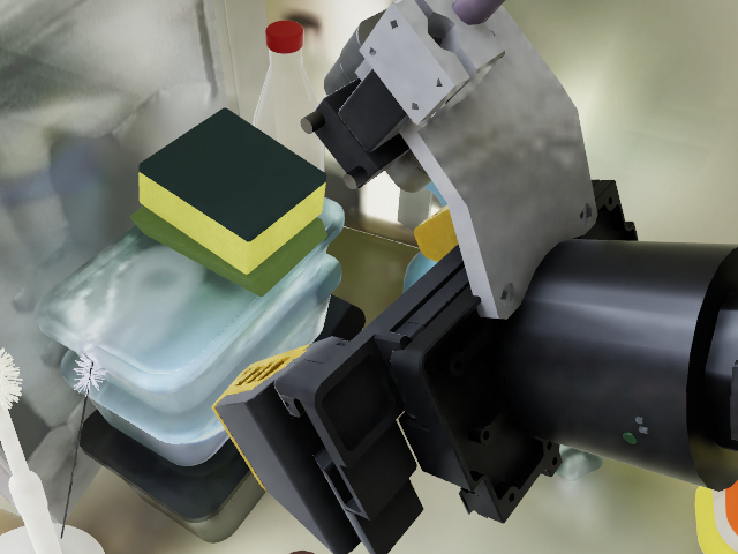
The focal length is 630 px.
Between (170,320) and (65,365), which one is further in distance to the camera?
(65,365)

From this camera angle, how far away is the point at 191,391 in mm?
373

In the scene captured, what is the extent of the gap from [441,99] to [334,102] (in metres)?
0.04

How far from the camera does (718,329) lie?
0.440 ft

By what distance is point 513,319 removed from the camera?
15.9 centimetres

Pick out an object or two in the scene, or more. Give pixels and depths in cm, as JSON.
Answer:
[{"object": "yellow green sponge", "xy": [218, 157], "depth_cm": 40.1}, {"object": "white bottle brush", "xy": [24, 483], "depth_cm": 35.4}, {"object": "small bristle brush", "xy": [82, 364], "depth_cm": 35.5}]

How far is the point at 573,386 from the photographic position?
14.7cm

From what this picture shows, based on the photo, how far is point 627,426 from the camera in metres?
0.14

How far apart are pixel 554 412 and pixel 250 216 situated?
0.25 meters

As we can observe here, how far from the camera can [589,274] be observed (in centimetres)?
15.1

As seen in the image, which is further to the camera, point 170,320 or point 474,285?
point 170,320

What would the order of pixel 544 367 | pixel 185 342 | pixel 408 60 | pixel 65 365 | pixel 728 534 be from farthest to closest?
pixel 728 534, pixel 65 365, pixel 185 342, pixel 544 367, pixel 408 60

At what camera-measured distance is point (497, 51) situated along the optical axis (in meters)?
0.12

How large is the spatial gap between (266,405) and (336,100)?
0.253 ft

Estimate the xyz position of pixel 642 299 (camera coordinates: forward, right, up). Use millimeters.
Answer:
(138, 60, -5)

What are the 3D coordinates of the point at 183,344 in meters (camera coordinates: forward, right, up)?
(0.363, -0.107, -0.039)

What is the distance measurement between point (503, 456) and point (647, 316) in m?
0.06

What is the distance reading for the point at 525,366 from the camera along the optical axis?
15.6 cm
